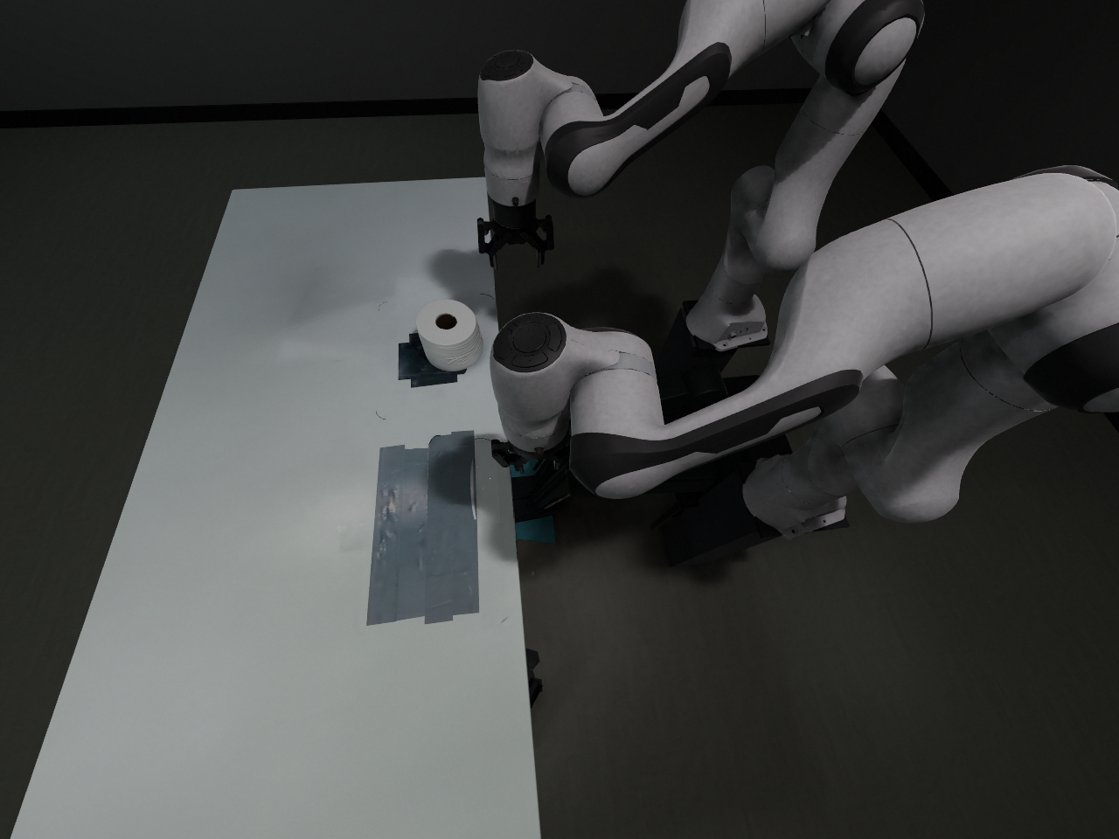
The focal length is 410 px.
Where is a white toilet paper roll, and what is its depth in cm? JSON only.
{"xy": [455, 351], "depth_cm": 90.1}
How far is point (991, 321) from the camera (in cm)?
29.4
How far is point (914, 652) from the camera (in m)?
1.391
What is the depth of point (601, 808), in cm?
118.3
